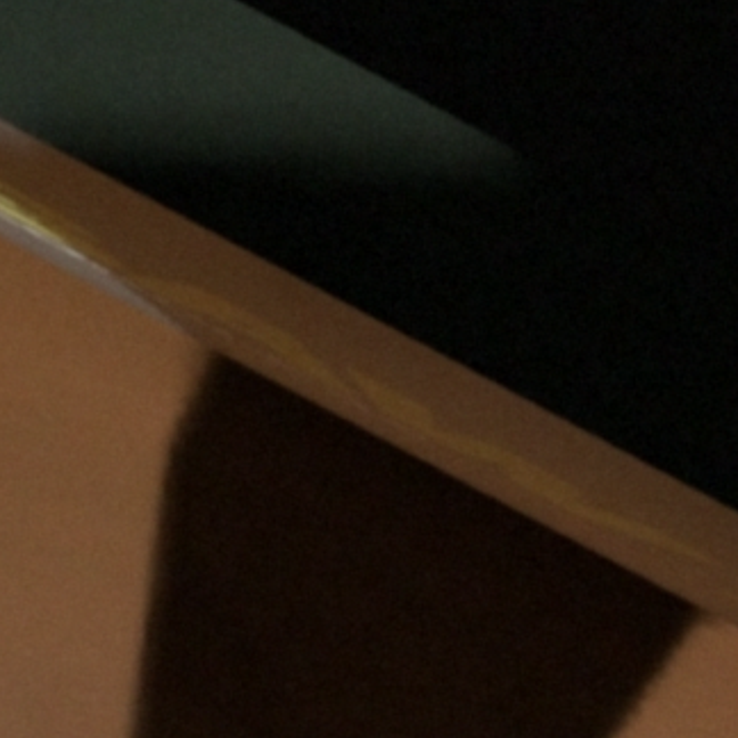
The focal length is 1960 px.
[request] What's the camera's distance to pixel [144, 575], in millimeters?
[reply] 217 millimeters
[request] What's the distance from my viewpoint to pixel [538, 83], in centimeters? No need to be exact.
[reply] 22 centimeters
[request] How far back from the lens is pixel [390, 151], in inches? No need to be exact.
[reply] 4 inches
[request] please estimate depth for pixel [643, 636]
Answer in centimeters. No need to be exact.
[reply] 22 centimeters
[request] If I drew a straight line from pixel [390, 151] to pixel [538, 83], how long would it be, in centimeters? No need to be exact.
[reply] 12 centimeters
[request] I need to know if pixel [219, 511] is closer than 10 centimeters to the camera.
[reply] No
